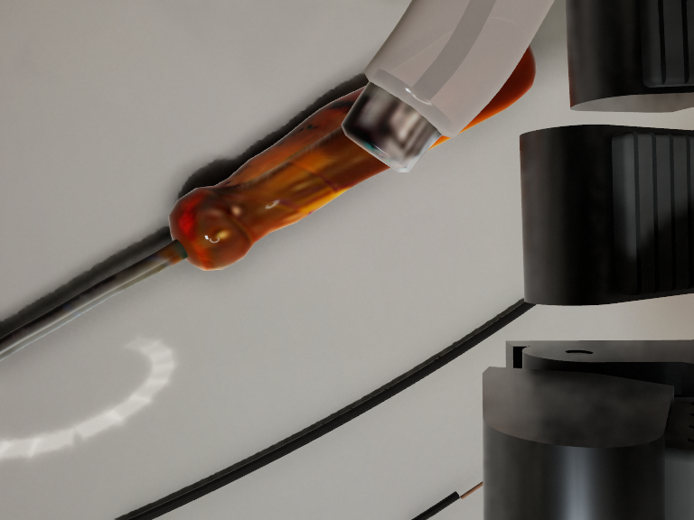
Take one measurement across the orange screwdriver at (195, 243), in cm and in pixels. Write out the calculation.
Physical size ≈ 1.7 cm
Endpoints: (173, 207), (211, 269)
Size in pixels = √((211 - 173)² + (269 - 207)²) = 73 px
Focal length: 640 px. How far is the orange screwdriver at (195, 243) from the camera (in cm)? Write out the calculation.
Depth = focal length · physical size / size in pixels = 640 · 1.7 / 73 = 14.9 cm
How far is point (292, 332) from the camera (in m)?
0.180
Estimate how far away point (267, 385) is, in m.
0.181
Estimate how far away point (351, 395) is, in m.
0.193
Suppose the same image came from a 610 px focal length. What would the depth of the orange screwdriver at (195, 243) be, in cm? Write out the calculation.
Depth = focal length · physical size / size in pixels = 610 · 1.7 / 73 = 14.2 cm
